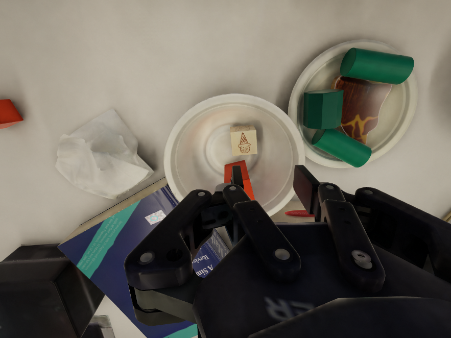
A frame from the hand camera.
(1) From the wrist camera's point of view, how high or low is the red cube block @ column 5, row 120 relative to the gripper's aim? [centimetres] Number only. Positive means up.
Solution: 2.8
(2) If I'm the end effector, what's the offset to the green cylinder @ column 385, row 64 from my fingertips? [centimetres] Number only. Count right and up and forward as positive.
Solution: (12.9, 9.0, 7.6)
(3) how far do I still have to push forward to be even with the red cube block @ column 5, row 120
[centimetres] Number only.
Solution: 8.6
(4) Give the two-axis move, ignoring depth, that centers the gripper on the green eight sided block @ column 323, row 102. [centimetres] Number only. Count right and up as positive.
Solution: (7.0, 5.1)
